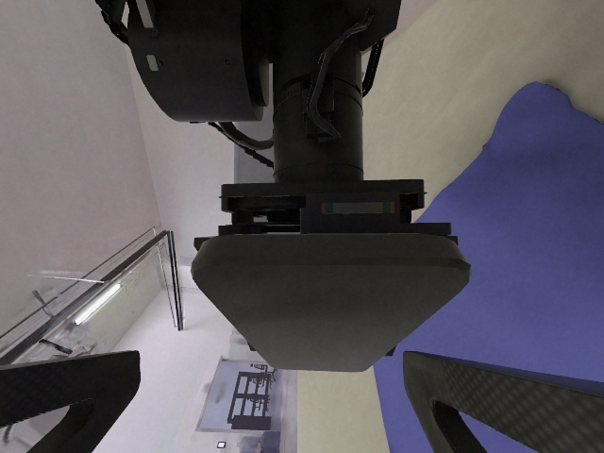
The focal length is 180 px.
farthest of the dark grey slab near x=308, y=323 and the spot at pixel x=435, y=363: The dark grey slab near x=308, y=323.
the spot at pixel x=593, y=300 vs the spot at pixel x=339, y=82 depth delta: 2.3 centimeters.
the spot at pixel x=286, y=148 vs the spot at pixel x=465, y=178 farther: The spot at pixel x=465, y=178.
